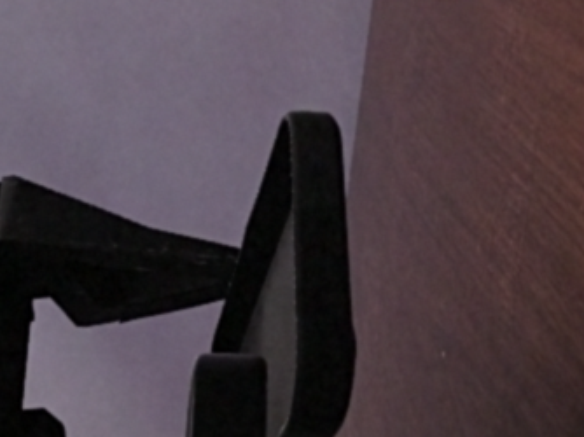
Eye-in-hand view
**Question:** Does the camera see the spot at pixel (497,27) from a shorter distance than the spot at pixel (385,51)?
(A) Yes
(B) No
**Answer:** A

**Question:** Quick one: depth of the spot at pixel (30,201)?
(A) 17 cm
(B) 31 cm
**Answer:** B

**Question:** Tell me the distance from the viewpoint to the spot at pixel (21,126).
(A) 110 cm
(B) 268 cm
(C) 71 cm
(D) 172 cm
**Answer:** C

